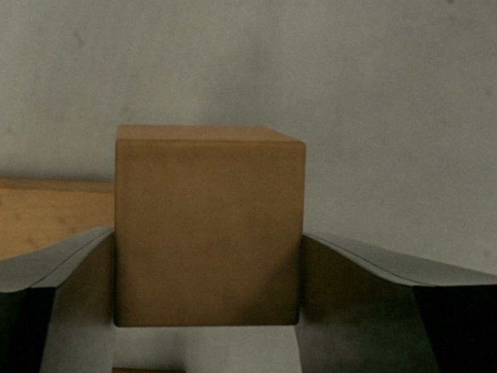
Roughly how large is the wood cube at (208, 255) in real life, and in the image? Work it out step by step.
True span: about 3.5 cm
Edges: (208, 326), (210, 125)
Apparent span = sqrt((210 - 208)^2 + (326 - 125)^2) = 201 px
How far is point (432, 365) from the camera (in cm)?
5.5
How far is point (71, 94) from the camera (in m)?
0.190
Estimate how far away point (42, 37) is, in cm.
18.8
